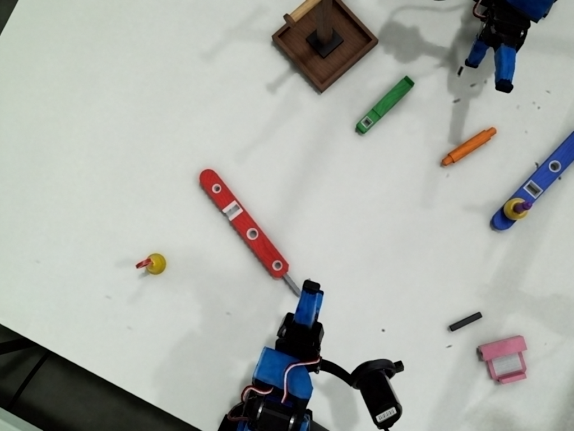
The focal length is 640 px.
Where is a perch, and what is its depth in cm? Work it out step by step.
Pixel: (330, 45)
Opposite edges: (294, 63), (351, 10)
Apparent span = √((351 - 294)² + (63 - 10)²) = 78 px
True span ≈ 10.2 cm
Distance = focal length · true span / apparent span = 640 · 10.2 / 78 = 83.7 cm
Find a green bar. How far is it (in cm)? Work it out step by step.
Pixel: (401, 90)
Opposite edges: (358, 130), (411, 79)
Apparent span = √((411 - 358)² + (130 - 79)²) = 74 px
True span ≈ 9.5 cm
Distance = focal length · true span / apparent span = 640 · 9.5 / 74 = 82.2 cm
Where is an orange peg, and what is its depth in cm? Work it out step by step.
Pixel: (467, 148)
Opposite edges: (442, 163), (496, 128)
Apparent span = √((496 - 442)² + (163 - 128)²) = 64 px
True span ≈ 8.1 cm
Distance = focal length · true span / apparent span = 640 · 8.1 / 64 = 81.0 cm
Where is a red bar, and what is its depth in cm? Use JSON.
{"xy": [257, 245], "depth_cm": 83.1}
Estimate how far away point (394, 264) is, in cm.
83.1
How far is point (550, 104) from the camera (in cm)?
83.4
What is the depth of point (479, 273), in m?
0.823
